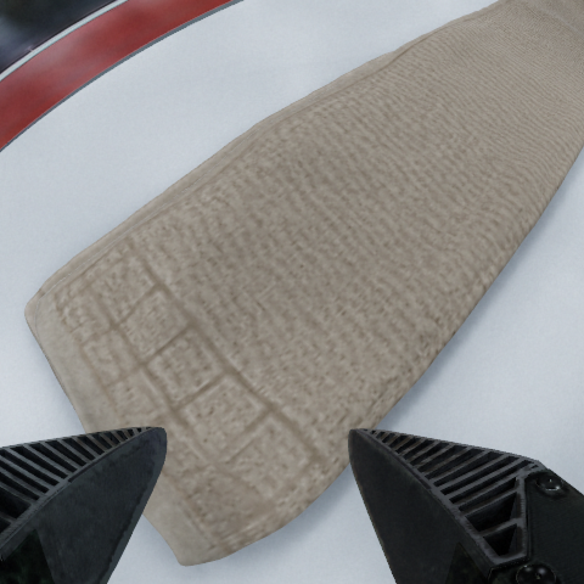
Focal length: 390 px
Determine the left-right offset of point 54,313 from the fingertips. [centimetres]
Best guess: 10.6 cm left.
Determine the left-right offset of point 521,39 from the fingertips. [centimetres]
Best guess: 25.3 cm right.
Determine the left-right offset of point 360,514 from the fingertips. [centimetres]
Best guess: 4.2 cm right.
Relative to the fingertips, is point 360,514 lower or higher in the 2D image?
Point 360,514 is lower in the 2D image.
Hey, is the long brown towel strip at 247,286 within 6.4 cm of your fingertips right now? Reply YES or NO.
NO.
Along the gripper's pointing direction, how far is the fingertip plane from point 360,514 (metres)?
About 0.037 m, forward only.
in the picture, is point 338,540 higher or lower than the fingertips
In the picture, point 338,540 appears lower than the fingertips.
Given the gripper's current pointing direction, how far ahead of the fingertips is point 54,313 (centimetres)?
It's 7.0 cm.
